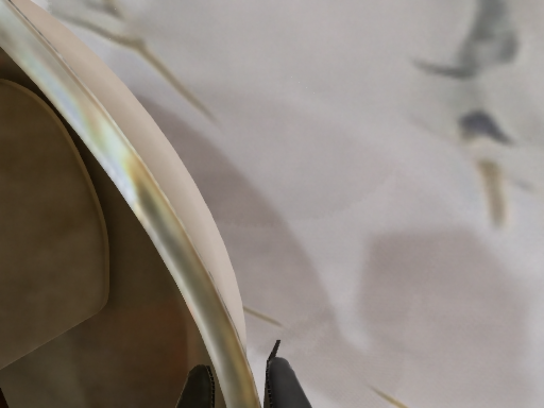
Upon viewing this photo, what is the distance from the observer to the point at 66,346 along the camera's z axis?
16.6 cm

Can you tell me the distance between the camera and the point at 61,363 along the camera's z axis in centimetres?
16.7

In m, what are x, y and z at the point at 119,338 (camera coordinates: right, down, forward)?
(-0.046, 0.041, 0.151)

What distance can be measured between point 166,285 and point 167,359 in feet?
0.09

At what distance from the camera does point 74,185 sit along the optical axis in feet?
0.38

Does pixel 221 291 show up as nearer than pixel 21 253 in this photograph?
Yes

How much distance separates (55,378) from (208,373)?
101 mm

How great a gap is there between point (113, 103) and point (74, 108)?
0.01m

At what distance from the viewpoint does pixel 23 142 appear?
0.353ft

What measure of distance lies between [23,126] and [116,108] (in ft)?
0.16

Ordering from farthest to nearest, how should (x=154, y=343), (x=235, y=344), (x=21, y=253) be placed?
(x=154, y=343) → (x=21, y=253) → (x=235, y=344)

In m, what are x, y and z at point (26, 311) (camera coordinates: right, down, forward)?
(-0.057, 0.025, 0.115)

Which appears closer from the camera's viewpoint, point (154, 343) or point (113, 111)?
point (113, 111)

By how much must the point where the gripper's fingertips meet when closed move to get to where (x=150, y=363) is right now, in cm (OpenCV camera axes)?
(-2.9, 1.2, 4.7)

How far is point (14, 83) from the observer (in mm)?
115

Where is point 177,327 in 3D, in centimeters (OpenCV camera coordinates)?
(-2.5, 3.3, 13.3)

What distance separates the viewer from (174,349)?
13.6 cm

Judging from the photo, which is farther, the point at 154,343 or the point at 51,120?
the point at 154,343

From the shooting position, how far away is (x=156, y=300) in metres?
0.13

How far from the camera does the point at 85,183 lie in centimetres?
11.8

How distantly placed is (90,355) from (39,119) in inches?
3.36

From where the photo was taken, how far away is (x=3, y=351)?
0.12 metres

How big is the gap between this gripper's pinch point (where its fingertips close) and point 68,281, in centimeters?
5.2

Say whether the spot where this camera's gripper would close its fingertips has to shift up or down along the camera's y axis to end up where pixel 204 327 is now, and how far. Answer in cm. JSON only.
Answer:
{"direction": "up", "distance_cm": 1.8}

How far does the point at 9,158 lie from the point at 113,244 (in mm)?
34

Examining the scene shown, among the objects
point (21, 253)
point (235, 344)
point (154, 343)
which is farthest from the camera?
point (154, 343)

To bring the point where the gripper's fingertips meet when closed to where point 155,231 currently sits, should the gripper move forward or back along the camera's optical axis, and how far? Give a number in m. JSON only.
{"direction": "back", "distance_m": 0.035}
